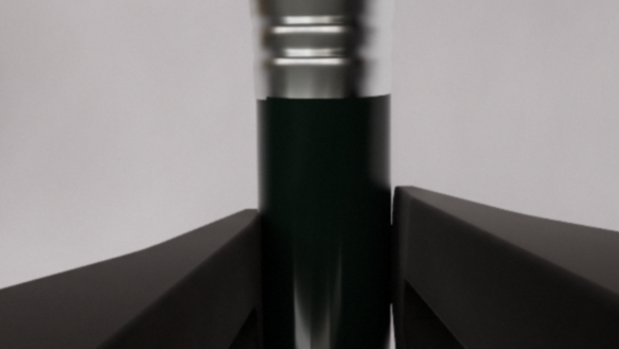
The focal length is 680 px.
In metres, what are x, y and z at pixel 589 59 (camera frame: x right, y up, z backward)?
(0.066, 0.027, -0.159)

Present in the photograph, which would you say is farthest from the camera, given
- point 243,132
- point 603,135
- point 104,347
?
point 243,132

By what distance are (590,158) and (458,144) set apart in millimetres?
31

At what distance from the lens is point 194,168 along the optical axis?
0.627 ft

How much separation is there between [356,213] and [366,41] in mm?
20

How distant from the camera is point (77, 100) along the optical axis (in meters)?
0.21

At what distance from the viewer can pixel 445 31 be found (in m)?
0.17

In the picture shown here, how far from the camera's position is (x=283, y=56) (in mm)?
76

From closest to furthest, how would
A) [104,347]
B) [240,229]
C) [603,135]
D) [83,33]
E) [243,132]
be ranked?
1. [104,347]
2. [240,229]
3. [603,135]
4. [243,132]
5. [83,33]

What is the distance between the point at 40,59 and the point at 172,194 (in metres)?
0.07

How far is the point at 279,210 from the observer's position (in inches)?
3.14

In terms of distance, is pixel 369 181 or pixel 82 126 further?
pixel 82 126

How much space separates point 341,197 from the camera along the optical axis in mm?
78

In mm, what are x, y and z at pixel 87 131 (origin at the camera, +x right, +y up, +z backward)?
(-66, 13, -205)

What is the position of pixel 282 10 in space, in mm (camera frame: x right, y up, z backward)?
(-3, 18, -75)

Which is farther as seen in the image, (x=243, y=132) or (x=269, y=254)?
(x=243, y=132)

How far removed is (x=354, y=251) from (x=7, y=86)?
17.4cm

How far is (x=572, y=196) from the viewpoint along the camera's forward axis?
0.16 meters

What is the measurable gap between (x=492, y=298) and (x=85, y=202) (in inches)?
6.94

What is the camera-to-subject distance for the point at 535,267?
36mm

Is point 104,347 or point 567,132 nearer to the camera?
point 104,347

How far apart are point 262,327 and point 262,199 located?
16 millimetres

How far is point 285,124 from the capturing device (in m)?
0.08
